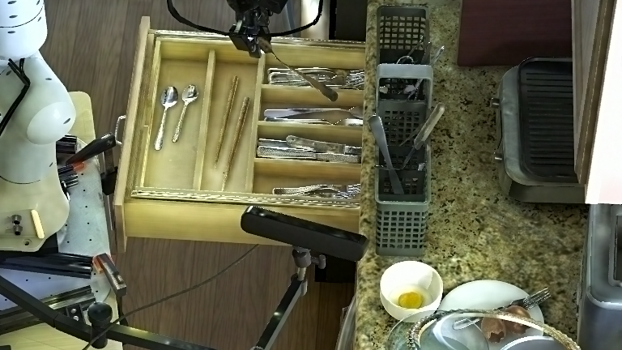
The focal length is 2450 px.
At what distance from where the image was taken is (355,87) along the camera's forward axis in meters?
4.688

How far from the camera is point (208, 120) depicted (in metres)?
4.644

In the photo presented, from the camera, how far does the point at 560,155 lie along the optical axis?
4.321 m

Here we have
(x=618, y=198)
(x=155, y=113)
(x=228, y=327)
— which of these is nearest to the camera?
(x=618, y=198)

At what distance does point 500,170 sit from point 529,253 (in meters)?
0.164

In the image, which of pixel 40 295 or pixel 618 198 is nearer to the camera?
pixel 618 198

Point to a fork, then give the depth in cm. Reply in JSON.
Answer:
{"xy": [342, 80], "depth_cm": 470.3}

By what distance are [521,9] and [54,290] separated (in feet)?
3.252

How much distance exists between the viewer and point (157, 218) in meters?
4.475

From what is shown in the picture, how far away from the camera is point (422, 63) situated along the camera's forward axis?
14.392 ft

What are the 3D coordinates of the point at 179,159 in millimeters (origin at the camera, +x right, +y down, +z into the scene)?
(-246, -30, 4578)

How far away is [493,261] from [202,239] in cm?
57.1

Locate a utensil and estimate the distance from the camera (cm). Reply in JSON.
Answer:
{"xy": [376, 126], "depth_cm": 423.2}

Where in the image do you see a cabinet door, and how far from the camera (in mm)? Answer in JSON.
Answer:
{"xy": [588, 69], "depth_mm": 3596}

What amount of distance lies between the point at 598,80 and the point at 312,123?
114.7cm

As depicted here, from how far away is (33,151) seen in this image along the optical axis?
4179mm

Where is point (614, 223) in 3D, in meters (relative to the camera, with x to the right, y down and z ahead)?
(0.506, 0.080, 4.092)

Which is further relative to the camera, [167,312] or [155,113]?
[167,312]

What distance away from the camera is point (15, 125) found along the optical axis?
4.077m

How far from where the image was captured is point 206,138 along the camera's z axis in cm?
461.1

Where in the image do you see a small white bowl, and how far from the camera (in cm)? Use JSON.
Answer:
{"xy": [400, 283], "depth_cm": 421.9}
